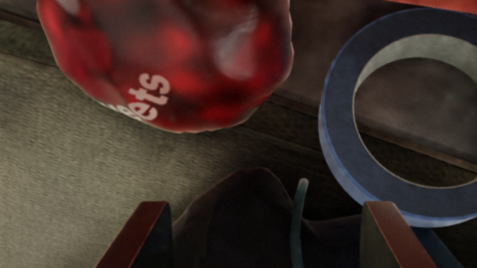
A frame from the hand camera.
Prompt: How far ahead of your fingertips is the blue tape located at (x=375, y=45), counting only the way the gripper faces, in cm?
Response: 15.3 centimeters

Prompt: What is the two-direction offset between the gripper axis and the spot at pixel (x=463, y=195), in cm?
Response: Right by 8.7 centimeters / down by 3.1 centimeters

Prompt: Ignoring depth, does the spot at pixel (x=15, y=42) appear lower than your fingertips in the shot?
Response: No

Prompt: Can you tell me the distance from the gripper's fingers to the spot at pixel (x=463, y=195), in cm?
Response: 14.7 centimeters

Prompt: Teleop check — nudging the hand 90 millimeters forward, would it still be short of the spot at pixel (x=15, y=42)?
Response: Yes

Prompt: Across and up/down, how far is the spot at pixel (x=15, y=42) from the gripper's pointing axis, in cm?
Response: Left by 14.8 centimeters / up by 3.0 centimeters

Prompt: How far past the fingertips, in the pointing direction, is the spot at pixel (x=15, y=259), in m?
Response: 0.232 meters

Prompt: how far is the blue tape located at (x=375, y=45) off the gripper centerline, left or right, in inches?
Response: Right by 2.0 inches

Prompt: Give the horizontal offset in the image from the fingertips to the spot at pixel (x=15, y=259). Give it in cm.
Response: Left by 18.3 centimeters

